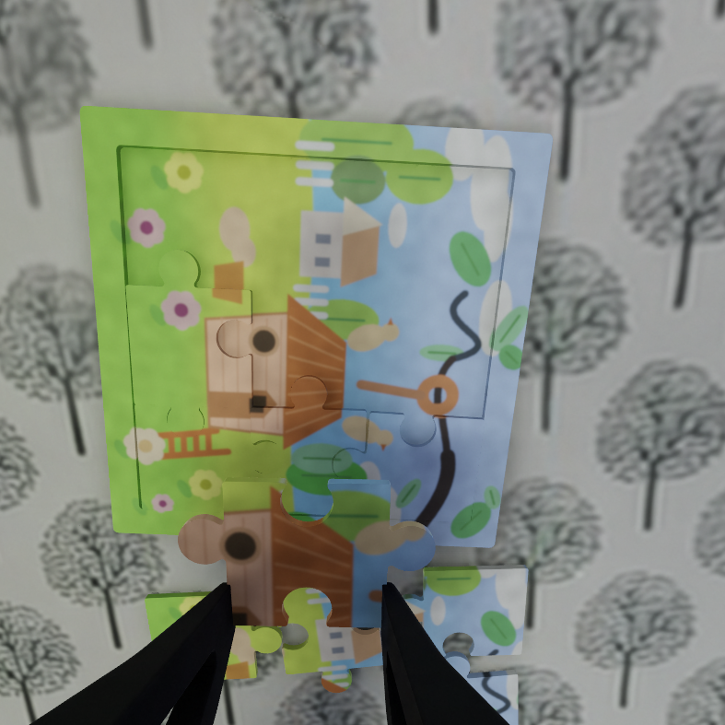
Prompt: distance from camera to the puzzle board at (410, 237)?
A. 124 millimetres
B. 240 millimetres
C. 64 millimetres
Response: A

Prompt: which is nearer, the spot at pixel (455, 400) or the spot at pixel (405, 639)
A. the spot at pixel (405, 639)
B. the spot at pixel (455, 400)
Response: A

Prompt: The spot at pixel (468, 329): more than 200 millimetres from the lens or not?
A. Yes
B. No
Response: B

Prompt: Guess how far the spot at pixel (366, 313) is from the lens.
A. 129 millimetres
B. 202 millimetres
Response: A

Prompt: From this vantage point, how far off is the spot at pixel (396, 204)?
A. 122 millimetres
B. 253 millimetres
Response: A

